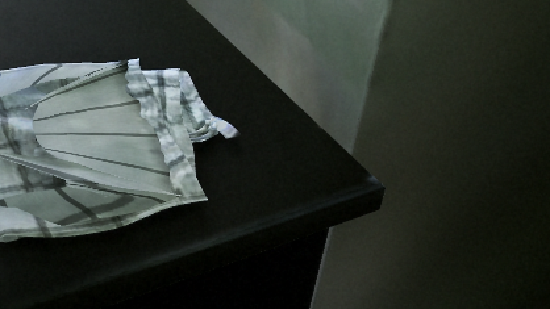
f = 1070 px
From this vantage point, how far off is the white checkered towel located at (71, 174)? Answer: 57.1 cm.
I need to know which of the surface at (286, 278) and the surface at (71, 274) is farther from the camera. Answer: The surface at (286, 278).
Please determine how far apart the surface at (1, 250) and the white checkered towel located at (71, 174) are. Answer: 5.8 cm.
